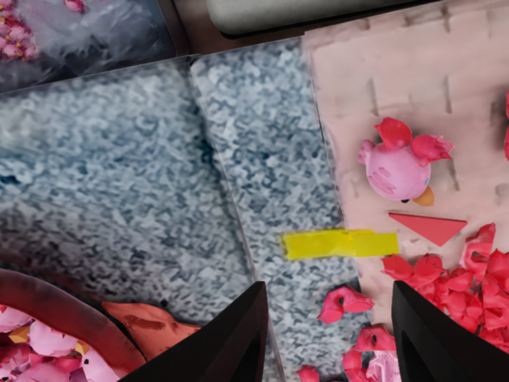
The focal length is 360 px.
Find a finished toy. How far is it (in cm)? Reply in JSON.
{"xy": [407, 178], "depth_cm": 15.4}
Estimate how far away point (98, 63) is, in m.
0.803
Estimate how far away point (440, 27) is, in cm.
15.7
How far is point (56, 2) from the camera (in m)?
0.781
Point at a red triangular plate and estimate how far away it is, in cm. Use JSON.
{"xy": [443, 226], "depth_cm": 19.2}
